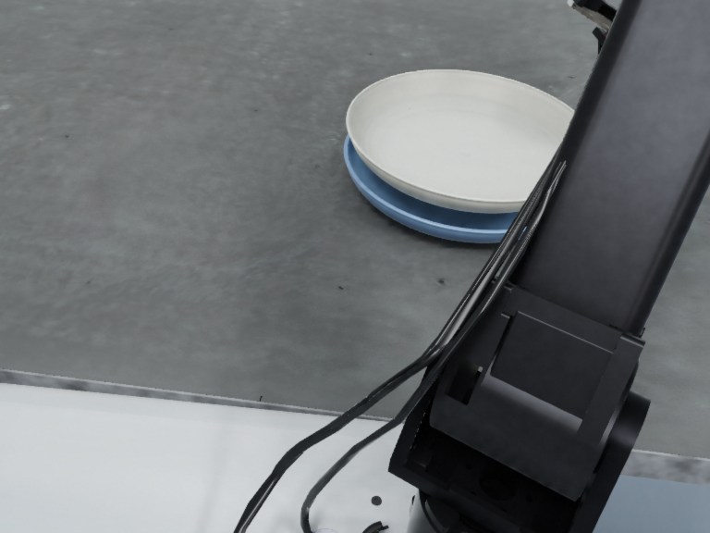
Question: Please give distance of the point at (330, 178) from the white plate at (428, 114). (Unit: inches)
Answer: 4.2 in

Question: Now find how far the point at (144, 172) is from the point at (467, 214). (Unit: inches)
Answer: About 10.3 in.

Question: I want to know how far the white plate at (428, 114) is from the camera. (Unit: inches)
Answer: 23.9 in, roughly.

